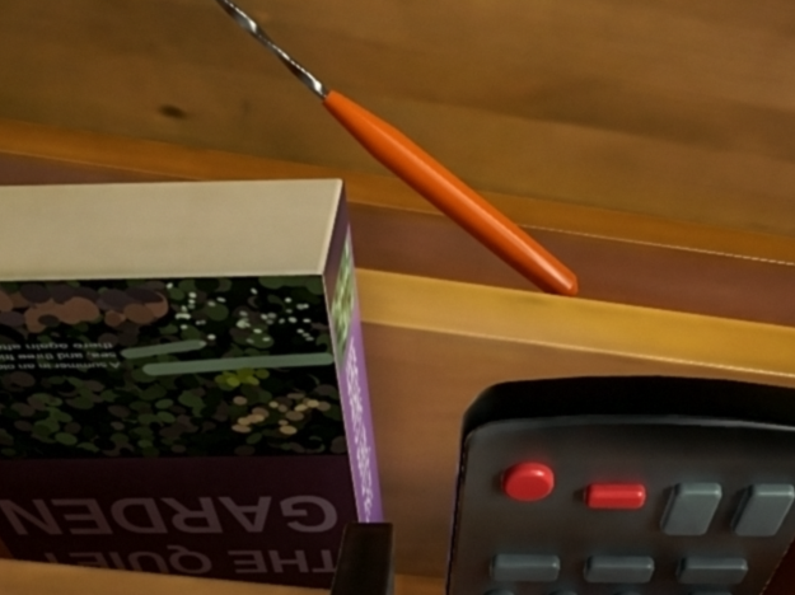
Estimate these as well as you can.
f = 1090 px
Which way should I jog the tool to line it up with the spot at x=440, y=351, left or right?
Going by the photo, left.
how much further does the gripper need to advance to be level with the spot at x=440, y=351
About 11.5 cm, forward only.
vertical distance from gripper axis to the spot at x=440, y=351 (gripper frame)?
About 0.4 cm up.
